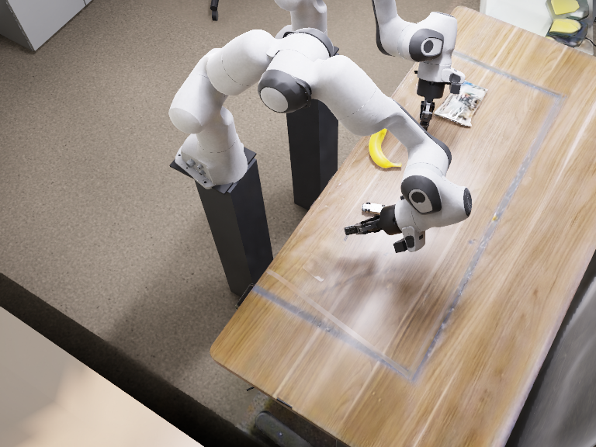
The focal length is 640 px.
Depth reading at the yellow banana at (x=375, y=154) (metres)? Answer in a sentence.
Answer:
The scene depth at the yellow banana at (x=375, y=154) is 1.89 m.
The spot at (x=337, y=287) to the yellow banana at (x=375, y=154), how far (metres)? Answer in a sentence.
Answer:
The yellow banana at (x=375, y=154) lies at a distance from the spot at (x=337, y=287) of about 0.43 m.
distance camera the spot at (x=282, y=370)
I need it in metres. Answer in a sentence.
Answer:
Measured from the camera, the spot at (x=282, y=370) is 1.62 m away.
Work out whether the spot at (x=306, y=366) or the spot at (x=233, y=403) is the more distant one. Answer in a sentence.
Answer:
Given the spot at (x=306, y=366) and the spot at (x=233, y=403), the farther one from the lens is the spot at (x=233, y=403).
